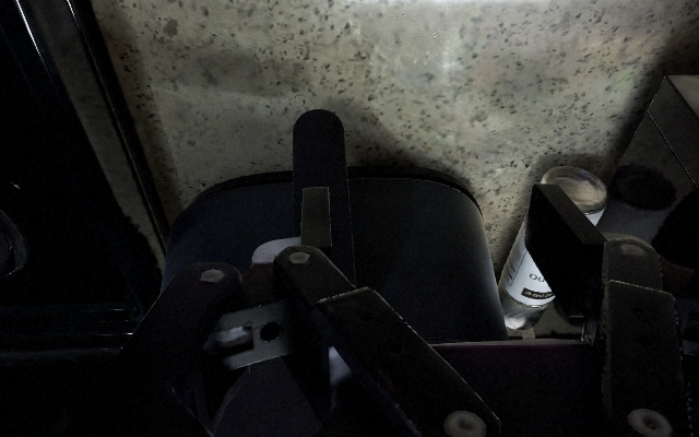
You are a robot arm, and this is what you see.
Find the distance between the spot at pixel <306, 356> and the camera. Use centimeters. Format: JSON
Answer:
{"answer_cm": 12.6}
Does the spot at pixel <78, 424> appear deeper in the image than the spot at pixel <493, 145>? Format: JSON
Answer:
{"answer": false}
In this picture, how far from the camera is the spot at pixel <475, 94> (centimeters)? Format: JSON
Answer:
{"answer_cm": 39.2}
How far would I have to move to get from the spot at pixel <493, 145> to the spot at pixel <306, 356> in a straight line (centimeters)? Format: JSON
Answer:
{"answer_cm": 33.7}
